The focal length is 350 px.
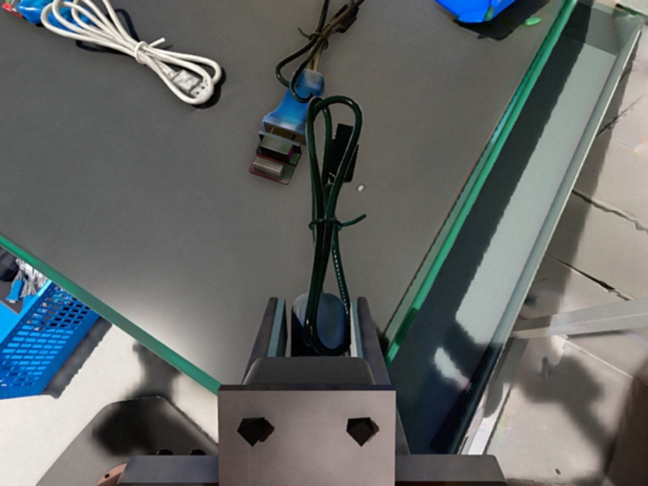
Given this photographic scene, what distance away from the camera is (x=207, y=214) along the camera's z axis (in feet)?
0.79

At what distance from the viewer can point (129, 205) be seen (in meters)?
0.24

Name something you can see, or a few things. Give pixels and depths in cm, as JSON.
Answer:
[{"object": "blue basket", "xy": [18, 348], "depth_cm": 86.8}]

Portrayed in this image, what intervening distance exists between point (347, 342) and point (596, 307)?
2.314 ft

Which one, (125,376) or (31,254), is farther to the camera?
(125,376)

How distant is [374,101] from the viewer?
268 mm

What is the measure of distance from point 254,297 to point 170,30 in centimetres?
23.7

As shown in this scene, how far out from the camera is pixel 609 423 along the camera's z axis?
98.7cm

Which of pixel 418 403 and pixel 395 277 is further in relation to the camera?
pixel 418 403

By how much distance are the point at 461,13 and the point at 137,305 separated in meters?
0.33

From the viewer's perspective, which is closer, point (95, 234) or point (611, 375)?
point (95, 234)

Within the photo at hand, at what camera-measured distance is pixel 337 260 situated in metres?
0.16

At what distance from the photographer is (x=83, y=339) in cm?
107.0

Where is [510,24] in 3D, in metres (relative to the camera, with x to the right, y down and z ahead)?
(0.154, -0.182, 0.292)

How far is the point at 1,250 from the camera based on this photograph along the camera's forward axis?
3.086 feet

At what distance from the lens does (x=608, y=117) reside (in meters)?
0.44

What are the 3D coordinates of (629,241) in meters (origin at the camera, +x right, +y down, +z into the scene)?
(0.511, -0.002, 0.589)

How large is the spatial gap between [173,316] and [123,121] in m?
0.15
